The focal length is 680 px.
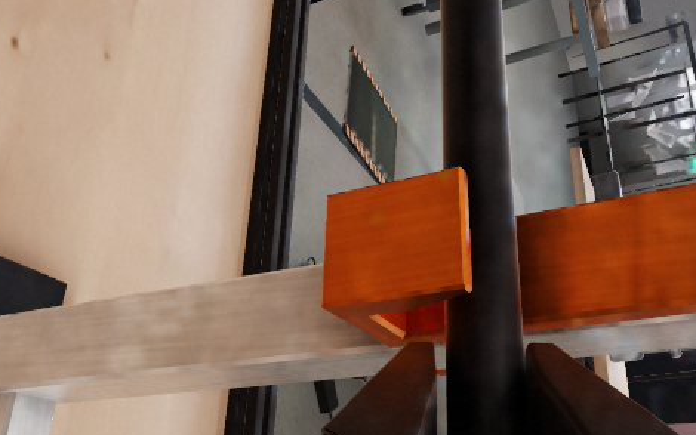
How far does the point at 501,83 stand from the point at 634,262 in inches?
1.54

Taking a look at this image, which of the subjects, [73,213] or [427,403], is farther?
[73,213]

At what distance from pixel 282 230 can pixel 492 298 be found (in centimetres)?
32.6

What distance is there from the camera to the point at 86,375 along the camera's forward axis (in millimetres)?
157

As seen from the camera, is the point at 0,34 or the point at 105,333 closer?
the point at 105,333

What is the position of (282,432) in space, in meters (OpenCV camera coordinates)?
(-0.186, 0.611, 1.910)

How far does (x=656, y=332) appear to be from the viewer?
0.111m

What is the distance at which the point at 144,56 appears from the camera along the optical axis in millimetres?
358

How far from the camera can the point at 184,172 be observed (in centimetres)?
37.1

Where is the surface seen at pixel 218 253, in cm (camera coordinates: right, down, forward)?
(-7.3, 2.1, 38.5)

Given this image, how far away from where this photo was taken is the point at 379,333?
116mm

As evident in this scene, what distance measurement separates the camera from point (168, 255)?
347mm

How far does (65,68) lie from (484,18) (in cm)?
23.8

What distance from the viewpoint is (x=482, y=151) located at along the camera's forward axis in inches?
4.42

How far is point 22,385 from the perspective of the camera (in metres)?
0.165

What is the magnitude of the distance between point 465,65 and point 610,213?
0.036 metres

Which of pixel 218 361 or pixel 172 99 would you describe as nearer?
pixel 218 361

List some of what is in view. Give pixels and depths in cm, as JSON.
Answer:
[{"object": "hook", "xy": [680, 272], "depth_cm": 10.1}]
